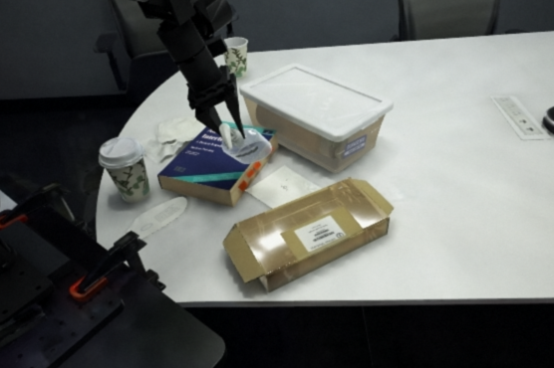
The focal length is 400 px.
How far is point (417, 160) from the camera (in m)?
0.928
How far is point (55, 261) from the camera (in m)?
0.528
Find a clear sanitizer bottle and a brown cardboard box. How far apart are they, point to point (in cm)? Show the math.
Clear sanitizer bottle: at (260, 149), depth ≈ 75.3 cm
Brown cardboard box: at (298, 226), depth ≈ 70.9 cm
Gap across the image ≈ 15.7 cm
Depth gap = 75.3 - 70.9 = 4.4 cm
Distance = √(gap across the image² + depth gap²) = √(15.7² + 4.4²) = 16.3 cm
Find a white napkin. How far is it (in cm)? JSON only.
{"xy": [154, 144], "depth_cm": 102.4}
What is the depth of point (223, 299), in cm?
66.8
